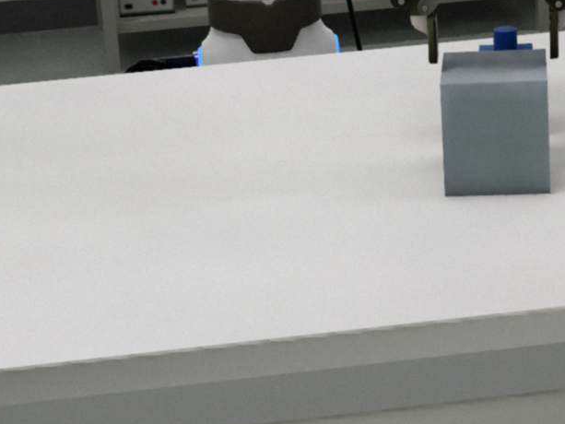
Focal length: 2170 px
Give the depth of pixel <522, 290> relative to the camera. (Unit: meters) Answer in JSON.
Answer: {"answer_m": 1.5}
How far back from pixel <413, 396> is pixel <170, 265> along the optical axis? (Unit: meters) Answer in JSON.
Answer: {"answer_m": 1.0}
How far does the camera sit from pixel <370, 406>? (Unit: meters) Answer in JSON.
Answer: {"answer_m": 0.6}
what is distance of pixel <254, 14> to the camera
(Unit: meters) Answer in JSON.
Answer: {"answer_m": 2.2}
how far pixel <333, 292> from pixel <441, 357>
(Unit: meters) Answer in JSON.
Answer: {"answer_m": 0.9}
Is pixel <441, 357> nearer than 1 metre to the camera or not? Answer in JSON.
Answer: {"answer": true}
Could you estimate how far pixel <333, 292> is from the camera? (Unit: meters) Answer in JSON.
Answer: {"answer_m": 1.5}
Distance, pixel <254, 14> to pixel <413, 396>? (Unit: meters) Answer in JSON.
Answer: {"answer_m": 1.6}
